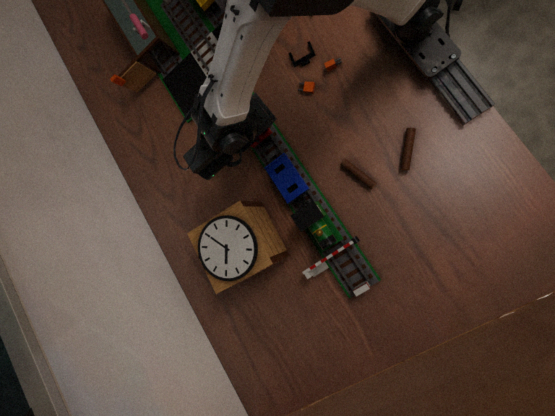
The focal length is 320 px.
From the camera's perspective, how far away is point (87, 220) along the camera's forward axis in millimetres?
700

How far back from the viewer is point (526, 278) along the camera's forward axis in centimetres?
59.3

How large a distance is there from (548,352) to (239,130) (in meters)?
0.545

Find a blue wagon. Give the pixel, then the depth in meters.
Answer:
[288, 179], 0.688 meters

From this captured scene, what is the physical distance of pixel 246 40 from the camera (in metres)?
0.346

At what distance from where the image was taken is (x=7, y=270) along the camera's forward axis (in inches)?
19.98

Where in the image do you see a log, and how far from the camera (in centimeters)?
[363, 179], 67.0 centimeters

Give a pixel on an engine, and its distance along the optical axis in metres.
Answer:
(313, 218), 0.629 metres

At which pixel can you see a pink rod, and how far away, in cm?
[141, 28], 73.6 cm

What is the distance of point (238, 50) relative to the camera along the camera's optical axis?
0.359 m

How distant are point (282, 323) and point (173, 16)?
819 mm

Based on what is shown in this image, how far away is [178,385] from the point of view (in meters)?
0.653

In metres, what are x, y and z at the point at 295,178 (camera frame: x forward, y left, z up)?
(0.683, -0.038, 0.063)

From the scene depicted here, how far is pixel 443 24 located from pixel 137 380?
1598 mm

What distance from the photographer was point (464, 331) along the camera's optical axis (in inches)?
24.61

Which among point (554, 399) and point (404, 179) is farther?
point (404, 179)

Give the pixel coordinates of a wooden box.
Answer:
[273, 249]

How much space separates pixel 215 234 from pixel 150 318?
0.239 m

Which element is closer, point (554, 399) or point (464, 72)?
point (554, 399)

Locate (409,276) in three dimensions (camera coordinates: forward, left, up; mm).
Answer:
(657, -272, -143)

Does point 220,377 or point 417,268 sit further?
point 220,377

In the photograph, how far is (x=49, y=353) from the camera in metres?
0.491
